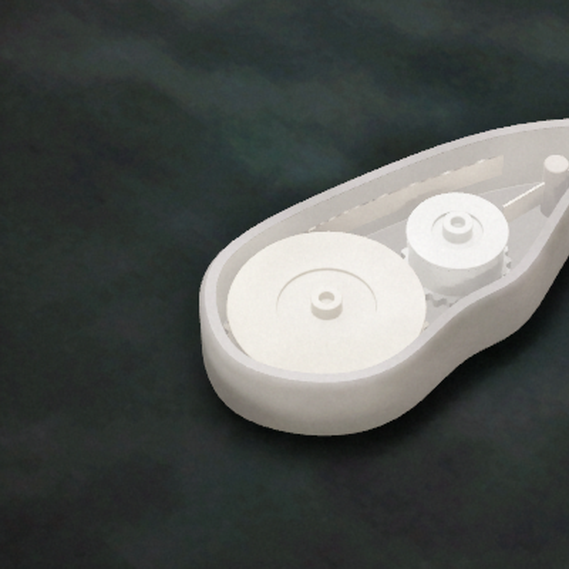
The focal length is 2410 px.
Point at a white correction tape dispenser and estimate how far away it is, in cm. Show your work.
Position in the image: (350, 278)
Endpoints: (388, 165), (480, 349)
Size in pixels = √((480 - 388)² + (349 - 165)²) = 206 px
Physical size ≈ 3.7 cm
Distance = focal length × physical size / size in pixels = 2410 × 3.7 / 206 = 43.3 cm
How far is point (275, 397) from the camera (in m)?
0.38
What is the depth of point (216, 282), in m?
0.39
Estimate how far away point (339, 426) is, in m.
0.39
